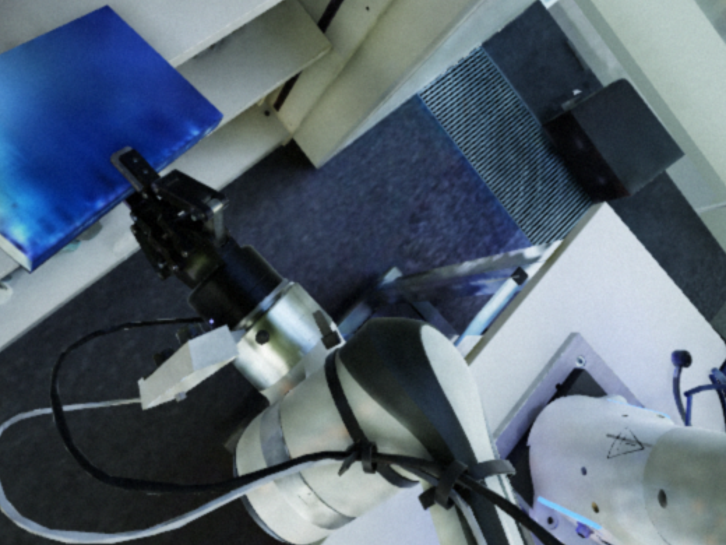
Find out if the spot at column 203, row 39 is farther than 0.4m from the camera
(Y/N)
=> Y.
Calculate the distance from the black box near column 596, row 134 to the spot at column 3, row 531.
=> 1.830m.
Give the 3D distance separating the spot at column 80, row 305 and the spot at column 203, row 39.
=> 0.857m.
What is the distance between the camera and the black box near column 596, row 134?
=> 1.652m.
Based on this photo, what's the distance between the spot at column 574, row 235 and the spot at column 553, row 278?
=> 0.074m.
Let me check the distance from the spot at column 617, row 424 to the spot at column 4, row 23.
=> 0.720m.
